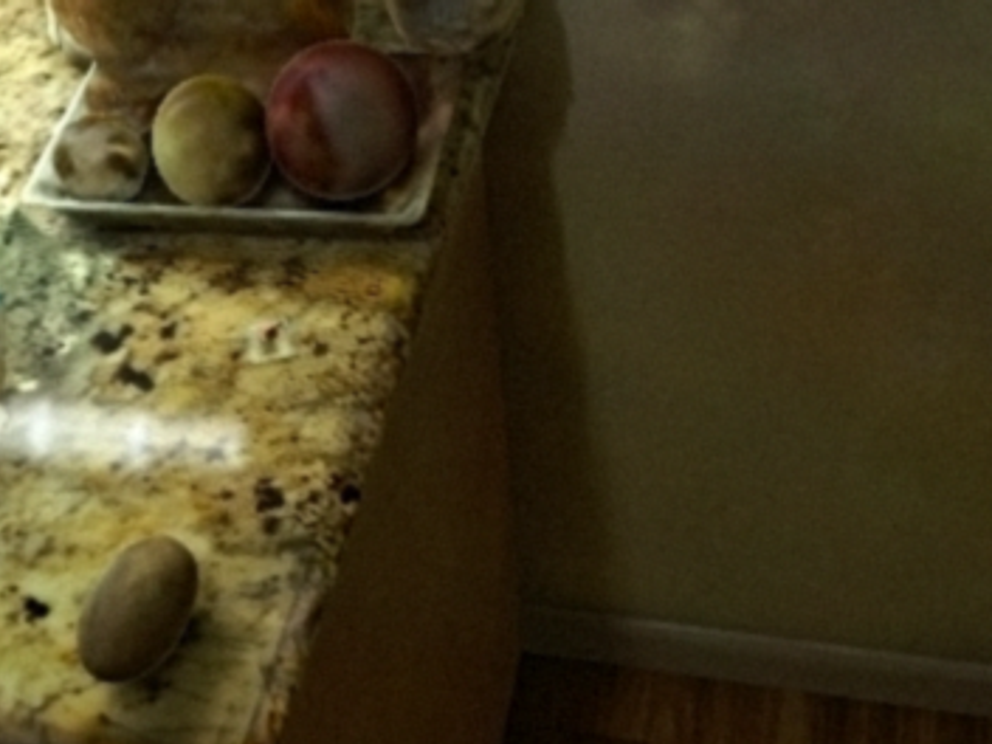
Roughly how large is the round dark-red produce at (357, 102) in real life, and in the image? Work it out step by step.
Real size ≈ 9.6 cm
Edges: (286, 174), (397, 63)
Size in pixels = sqrt((397 - 286)^2 + (174 - 63)^2) = 157 px
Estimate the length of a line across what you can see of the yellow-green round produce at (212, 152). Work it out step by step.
Real size ≈ 8.0 cm
Edges: (212, 76), (212, 207)
Size in pixels = 207 - 76 = 131 px
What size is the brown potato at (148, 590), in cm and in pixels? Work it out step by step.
Real size ≈ 8.2 cm
Edges: (96, 678), (178, 541)
Size in pixels = sqrt((178 - 96)^2 + (678 - 541)^2) = 160 px
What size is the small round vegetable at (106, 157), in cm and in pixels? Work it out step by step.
Real size ≈ 6.3 cm
Edges: (51, 157), (148, 157)
Size in pixels = 148 - 51 = 97 px
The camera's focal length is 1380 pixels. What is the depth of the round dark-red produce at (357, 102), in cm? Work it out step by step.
Distance = focal length * real size / size in pixels = 1380 * 9.6 / 157 = 84.4 cm
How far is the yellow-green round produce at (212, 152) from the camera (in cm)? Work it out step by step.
Distance = focal length * real size / size in pixels = 1380 * 8.0 / 131 = 84.3 cm
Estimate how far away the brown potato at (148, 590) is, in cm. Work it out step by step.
Distance = focal length * real size / size in pixels = 1380 * 8.2 / 160 = 70.7 cm
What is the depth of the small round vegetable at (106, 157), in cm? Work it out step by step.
Distance = focal length * real size / size in pixels = 1380 * 6.3 / 97 = 89.6 cm
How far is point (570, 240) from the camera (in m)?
1.22
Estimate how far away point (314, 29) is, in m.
0.90
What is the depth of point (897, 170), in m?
1.08
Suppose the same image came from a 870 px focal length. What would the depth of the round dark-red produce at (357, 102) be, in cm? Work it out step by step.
Distance = focal length * real size / size in pixels = 870 * 9.6 / 157 = 53.2 cm
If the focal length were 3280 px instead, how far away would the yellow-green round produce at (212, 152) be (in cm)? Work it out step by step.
Distance = focal length * real size / size in pixels = 3280 * 8.0 / 131 = 200.3 cm
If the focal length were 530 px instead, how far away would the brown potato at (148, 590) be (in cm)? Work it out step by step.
Distance = focal length * real size / size in pixels = 530 * 8.2 / 160 = 27.2 cm
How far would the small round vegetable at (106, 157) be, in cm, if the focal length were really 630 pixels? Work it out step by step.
Distance = focal length * real size / size in pixels = 630 * 6.3 / 97 = 40.9 cm
